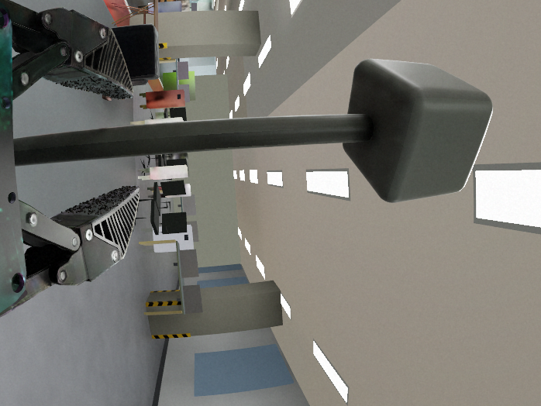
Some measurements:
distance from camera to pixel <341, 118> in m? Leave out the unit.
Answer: 0.190
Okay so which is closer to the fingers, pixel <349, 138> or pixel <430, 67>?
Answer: pixel <349, 138>
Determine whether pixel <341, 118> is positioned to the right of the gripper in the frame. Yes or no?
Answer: yes
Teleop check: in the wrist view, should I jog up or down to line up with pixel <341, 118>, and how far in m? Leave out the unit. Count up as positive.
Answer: 0.014
